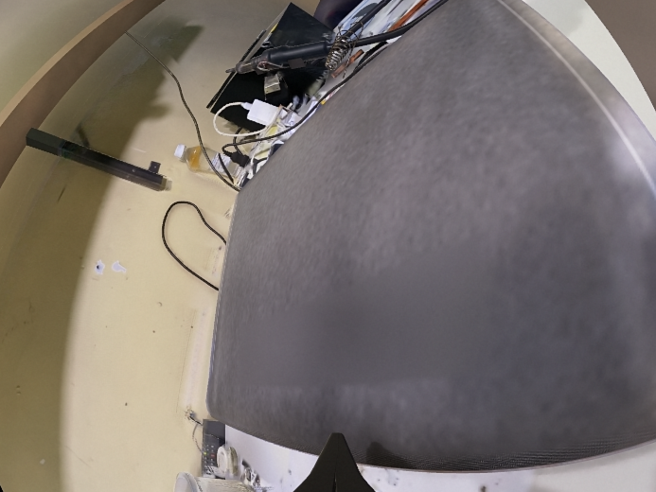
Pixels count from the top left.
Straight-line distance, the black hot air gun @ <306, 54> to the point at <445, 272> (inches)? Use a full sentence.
As the crow flies, the black hot air gun @ <306, 54> to the point at <445, 272> is 17.7 inches.

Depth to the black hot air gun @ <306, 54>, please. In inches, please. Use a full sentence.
Judging by eye, the black hot air gun @ <306, 54> is 16.9 inches from the camera.

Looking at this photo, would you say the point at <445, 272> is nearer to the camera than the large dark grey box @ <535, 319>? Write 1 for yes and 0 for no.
0

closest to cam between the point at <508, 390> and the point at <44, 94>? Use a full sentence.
Weighing the point at <508, 390> against the point at <44, 94> for camera distance, the nearer is the point at <508, 390>.

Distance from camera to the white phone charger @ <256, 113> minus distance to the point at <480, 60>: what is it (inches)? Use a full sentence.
From the viewpoint, the white phone charger @ <256, 113> is farther than the point at <480, 60> by approximately 16.8 inches.

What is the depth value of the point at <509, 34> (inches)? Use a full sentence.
The point at <509, 34> appears at a camera distance of 4.6 inches.

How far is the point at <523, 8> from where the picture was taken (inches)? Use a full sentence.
Judging by eye, the point at <523, 8> is 4.4 inches from the camera.

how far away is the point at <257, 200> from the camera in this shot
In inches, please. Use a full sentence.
Along the camera's viewing axis, the point at <257, 200> is 12.2 inches out.

